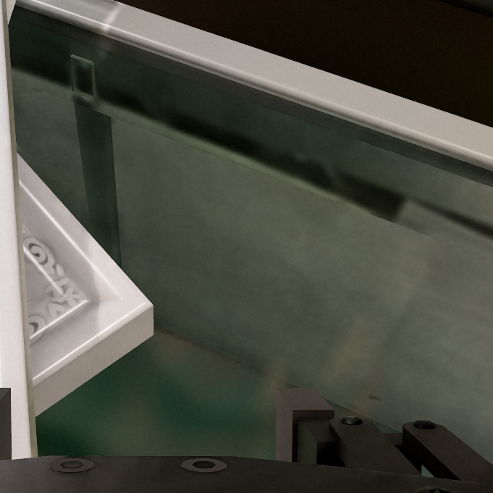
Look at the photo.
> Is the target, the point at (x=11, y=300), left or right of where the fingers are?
Left, judging by the image.
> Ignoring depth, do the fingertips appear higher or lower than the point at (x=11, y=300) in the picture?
The fingertips are lower in the picture.
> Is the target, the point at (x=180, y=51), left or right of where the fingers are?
Right, judging by the image.
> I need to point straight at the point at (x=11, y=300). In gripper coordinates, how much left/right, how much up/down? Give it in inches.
Move the gripper 1.3 inches left and 0.8 inches up.
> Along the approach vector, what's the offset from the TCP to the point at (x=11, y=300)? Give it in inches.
2.1 inches forward.
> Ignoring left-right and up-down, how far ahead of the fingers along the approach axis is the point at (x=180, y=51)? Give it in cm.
18.2 centimeters or so.
